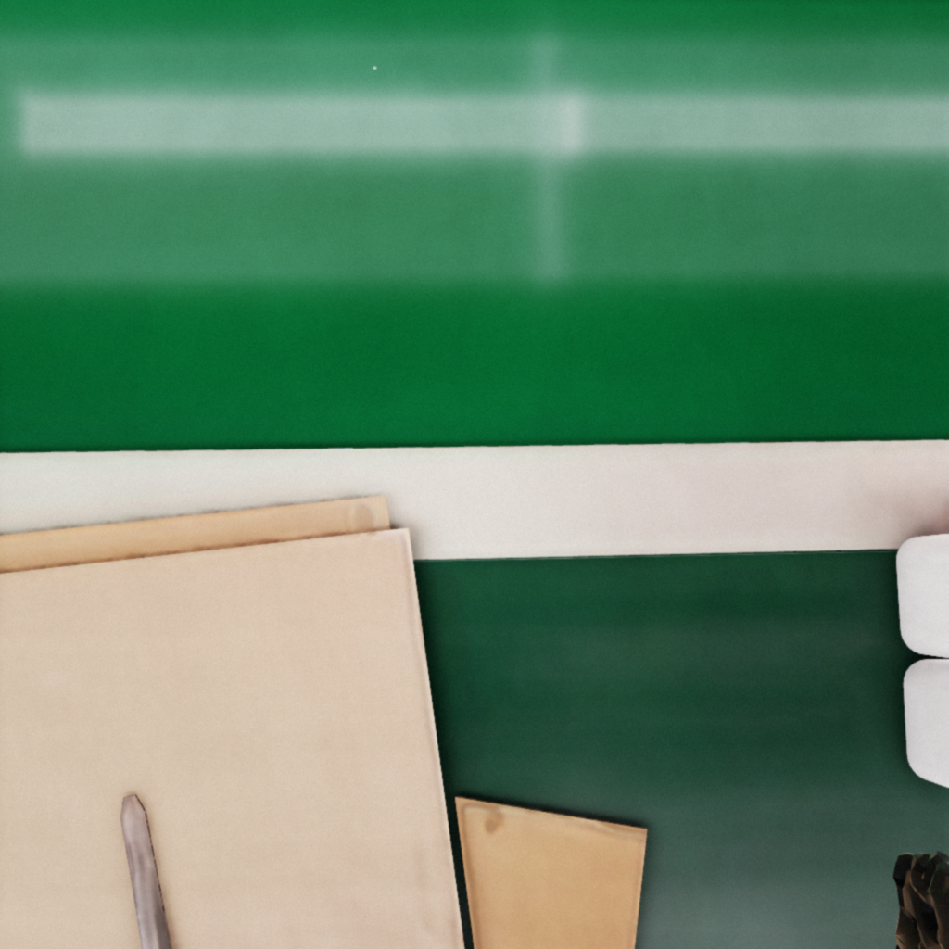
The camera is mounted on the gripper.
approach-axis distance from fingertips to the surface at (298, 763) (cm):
23.6
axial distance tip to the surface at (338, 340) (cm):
31.9
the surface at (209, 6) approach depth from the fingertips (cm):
38.4
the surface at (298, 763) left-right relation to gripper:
left
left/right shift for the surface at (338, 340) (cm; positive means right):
-2.8
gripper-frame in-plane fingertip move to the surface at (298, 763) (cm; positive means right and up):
[-4.3, -14.8]
